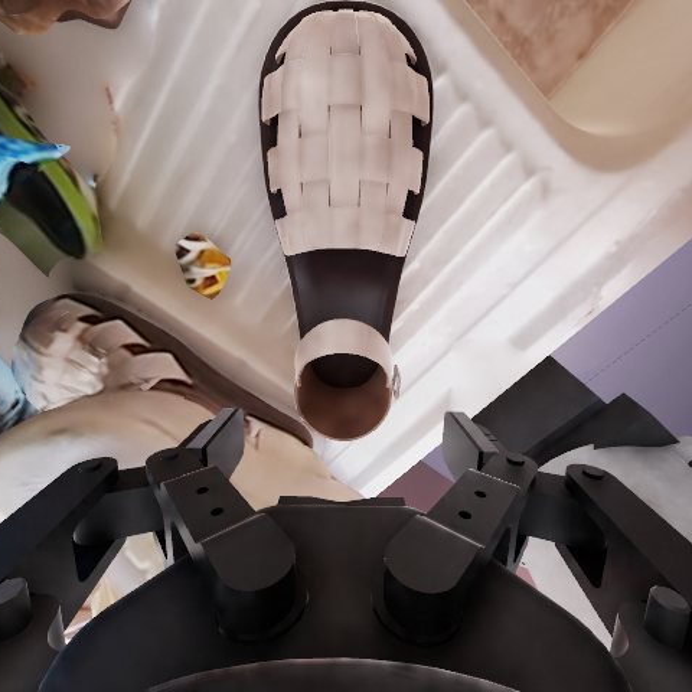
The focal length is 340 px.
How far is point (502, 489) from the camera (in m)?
0.077
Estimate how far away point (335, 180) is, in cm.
16.4
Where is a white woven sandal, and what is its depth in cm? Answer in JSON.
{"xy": [338, 202], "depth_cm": 16.7}
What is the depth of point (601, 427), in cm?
27.1
